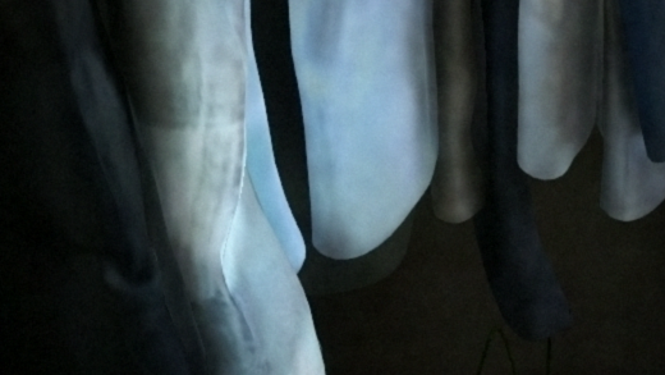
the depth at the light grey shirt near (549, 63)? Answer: 58.8 centimeters
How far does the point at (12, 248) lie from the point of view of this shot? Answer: 43.8 centimeters
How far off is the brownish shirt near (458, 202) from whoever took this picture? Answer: 64.2 centimeters
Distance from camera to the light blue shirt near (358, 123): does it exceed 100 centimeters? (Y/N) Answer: N
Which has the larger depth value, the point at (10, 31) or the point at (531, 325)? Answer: the point at (531, 325)
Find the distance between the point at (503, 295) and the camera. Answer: 66.3 centimeters
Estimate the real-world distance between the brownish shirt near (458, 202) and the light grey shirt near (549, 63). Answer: 7.8 centimeters
